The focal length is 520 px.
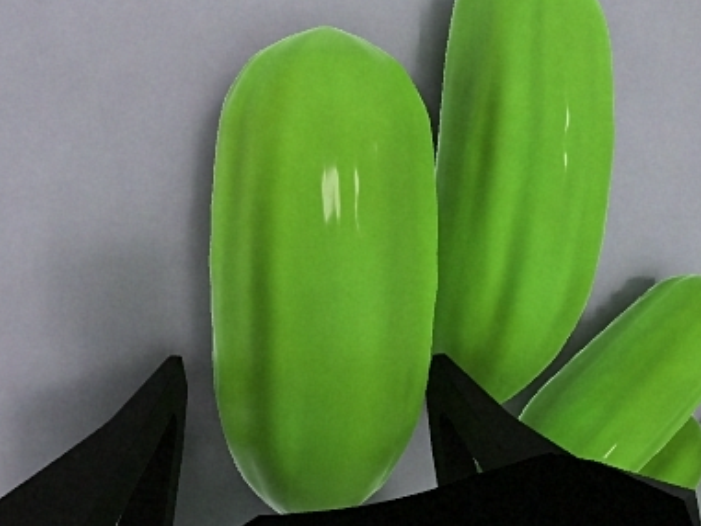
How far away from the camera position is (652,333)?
0.506ft

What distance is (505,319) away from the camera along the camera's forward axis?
0.119m

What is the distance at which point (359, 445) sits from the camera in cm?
10.3

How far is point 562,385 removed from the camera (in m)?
0.160

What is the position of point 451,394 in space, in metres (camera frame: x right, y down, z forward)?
(0.023, 0.030, 0.114)

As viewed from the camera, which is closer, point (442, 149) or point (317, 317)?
point (317, 317)

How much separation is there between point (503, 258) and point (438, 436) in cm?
4.6

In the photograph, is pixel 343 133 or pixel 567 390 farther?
pixel 567 390

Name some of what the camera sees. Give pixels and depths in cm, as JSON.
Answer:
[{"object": "green elongated vegetable", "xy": [643, 411], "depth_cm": 14.1}]

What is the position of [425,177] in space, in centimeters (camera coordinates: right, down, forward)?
(1.5, -1.7, 10.3)

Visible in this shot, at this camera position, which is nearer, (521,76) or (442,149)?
(521,76)

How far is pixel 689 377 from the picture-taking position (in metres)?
0.145

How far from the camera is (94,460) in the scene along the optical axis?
0.078 m

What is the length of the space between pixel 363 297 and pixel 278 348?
0.019 meters

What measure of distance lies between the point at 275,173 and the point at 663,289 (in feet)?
0.511

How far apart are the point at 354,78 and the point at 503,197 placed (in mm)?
46

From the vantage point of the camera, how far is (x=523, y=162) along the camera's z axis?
112 mm

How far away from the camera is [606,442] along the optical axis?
0.139 meters
